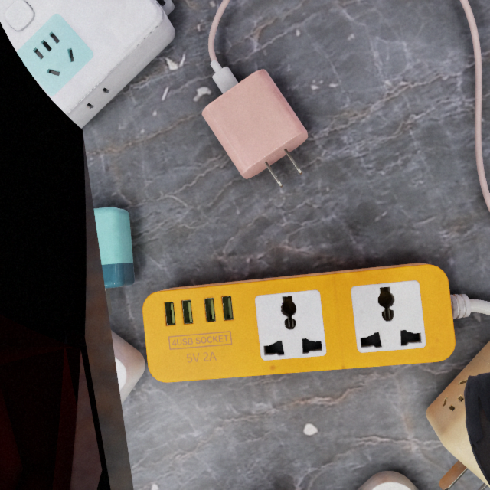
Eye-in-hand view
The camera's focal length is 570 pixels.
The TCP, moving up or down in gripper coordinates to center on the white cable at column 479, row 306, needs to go 8.6 centimetres down.
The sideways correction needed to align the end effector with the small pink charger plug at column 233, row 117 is 1.0 centimetres left.
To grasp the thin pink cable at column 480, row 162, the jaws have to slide right.
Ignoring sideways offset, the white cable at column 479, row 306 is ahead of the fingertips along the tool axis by 14.8 centimetres.
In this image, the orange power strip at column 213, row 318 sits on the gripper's left.
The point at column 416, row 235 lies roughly 21.3 centimetres from the fingertips.
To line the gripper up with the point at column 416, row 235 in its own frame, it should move 9.1 centimetres right and 6.2 centimetres down.
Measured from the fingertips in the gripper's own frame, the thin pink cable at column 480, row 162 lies 12.3 centimetres right, 2.4 centimetres down and 19.4 centimetres forward.
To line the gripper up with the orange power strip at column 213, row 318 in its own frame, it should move 2.1 centimetres left and 9.5 centimetres down.
